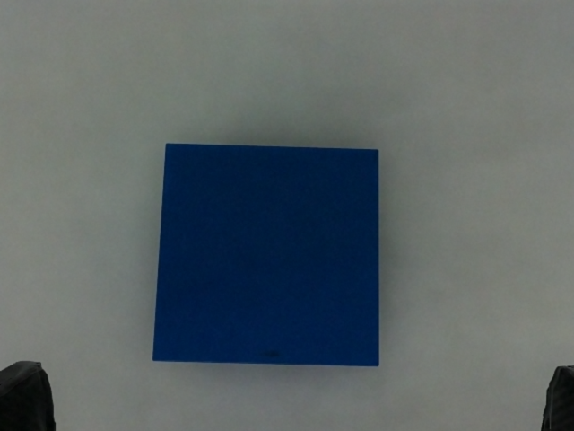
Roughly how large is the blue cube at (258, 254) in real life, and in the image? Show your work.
Real size ≈ 5.0 cm
Opposite edges: (158, 252), (379, 257)
Size in pixels = √((379 − 158)² + (257 − 252)²) = 221 px
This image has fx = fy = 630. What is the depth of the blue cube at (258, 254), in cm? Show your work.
Depth = focal length × real size / size in pixels = 630 × 5.0 / 221 = 14.3 cm
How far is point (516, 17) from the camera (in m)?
0.210
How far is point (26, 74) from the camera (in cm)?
20.2
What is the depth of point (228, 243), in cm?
14.4
